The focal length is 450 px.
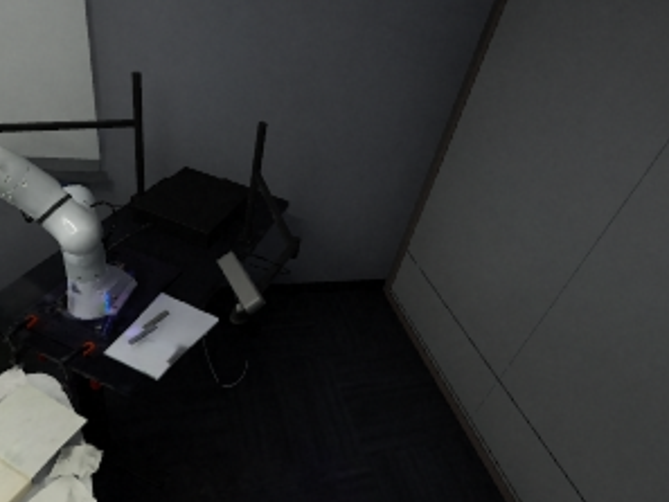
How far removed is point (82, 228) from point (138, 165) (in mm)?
777

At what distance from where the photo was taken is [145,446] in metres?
2.00

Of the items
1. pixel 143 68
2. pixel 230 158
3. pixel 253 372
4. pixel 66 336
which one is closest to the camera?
pixel 66 336

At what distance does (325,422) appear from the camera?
2308mm

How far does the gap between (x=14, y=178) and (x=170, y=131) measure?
1.04 meters

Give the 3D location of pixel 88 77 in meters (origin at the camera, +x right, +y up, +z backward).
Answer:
(-0.993, 0.698, -1.734)

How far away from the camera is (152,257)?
168.2 centimetres

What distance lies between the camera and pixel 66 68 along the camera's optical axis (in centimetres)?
168.8

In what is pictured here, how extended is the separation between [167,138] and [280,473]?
1.60 m

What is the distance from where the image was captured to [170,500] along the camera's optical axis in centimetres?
186.6

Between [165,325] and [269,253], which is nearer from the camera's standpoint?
[165,325]

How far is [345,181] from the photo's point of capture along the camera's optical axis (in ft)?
8.19

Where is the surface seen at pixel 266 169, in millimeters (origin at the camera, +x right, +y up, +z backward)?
(-359, 421, -2294)

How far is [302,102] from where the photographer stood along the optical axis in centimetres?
211.5

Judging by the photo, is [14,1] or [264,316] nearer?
[14,1]

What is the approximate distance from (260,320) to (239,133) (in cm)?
114.4

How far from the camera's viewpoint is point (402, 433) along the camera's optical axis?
236.3 cm

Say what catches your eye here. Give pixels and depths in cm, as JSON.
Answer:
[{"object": "book", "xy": [16, 433], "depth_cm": 120.0}]
